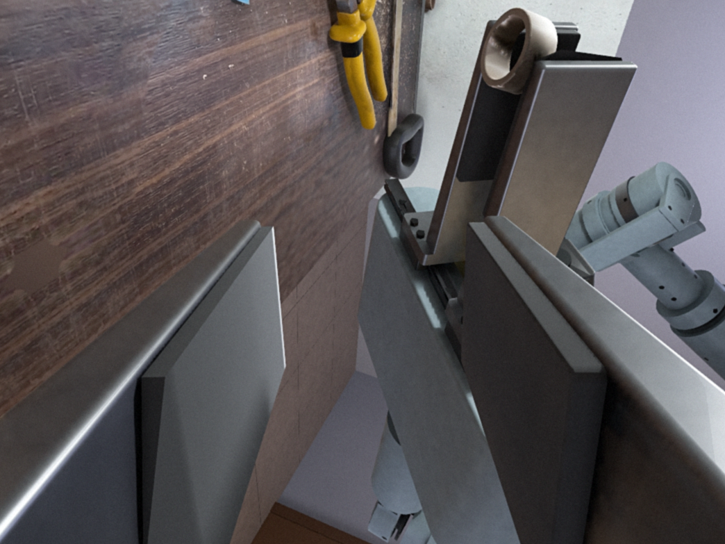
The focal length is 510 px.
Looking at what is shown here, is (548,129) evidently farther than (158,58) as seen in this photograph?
No

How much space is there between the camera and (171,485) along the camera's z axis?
1.81 inches

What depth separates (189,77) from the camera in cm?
28.2

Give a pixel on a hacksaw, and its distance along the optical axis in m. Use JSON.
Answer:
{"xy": [401, 169], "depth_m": 0.650}

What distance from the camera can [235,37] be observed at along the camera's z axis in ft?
1.011

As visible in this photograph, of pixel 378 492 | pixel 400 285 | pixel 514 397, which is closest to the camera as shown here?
pixel 514 397

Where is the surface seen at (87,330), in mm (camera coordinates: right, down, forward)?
(-139, 30, 267)

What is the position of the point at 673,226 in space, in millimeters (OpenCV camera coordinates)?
(274, -40, 438)

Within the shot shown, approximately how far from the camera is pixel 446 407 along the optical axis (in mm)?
192

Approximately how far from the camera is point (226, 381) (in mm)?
61

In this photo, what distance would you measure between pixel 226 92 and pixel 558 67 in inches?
9.36

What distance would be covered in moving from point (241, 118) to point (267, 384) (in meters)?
0.287

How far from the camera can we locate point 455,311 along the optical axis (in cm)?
18.5

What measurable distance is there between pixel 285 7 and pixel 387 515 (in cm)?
34.6

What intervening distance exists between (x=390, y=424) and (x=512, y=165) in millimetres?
180

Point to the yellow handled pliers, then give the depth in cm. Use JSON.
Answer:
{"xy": [359, 9], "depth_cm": 41.4}

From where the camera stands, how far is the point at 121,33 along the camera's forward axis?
234mm

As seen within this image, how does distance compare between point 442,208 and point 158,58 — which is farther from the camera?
point 158,58

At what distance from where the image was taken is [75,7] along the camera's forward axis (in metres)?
0.211
